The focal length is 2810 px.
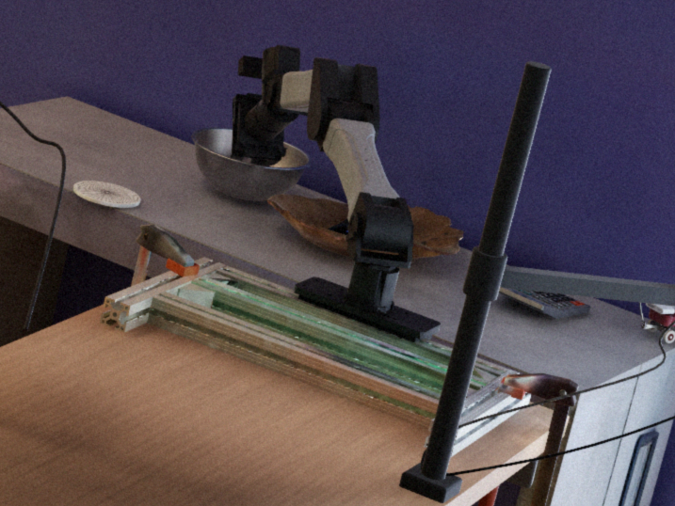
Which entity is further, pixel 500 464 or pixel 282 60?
pixel 282 60

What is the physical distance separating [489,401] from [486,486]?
172 mm

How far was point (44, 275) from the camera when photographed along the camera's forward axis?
481.9cm

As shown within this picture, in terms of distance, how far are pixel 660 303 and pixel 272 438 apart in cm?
49.9

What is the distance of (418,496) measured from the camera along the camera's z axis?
336.0 cm

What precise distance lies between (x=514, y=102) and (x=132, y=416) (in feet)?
4.107

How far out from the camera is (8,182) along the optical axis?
4.348 m

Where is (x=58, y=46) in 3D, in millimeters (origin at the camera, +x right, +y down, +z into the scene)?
(-477, -354, 4809)

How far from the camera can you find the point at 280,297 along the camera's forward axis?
3.854 metres

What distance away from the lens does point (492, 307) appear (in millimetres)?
4221

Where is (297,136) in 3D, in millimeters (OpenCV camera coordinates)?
(-65, -191, 4626)

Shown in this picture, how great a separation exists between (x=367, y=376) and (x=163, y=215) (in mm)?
763

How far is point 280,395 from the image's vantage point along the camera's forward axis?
140.96 inches

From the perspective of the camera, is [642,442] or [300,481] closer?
[300,481]

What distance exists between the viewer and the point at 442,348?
3.795 meters

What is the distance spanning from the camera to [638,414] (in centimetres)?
419.3

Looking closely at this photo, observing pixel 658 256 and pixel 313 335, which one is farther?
pixel 658 256

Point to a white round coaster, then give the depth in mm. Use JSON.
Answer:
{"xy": [120, 196], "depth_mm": 4297}
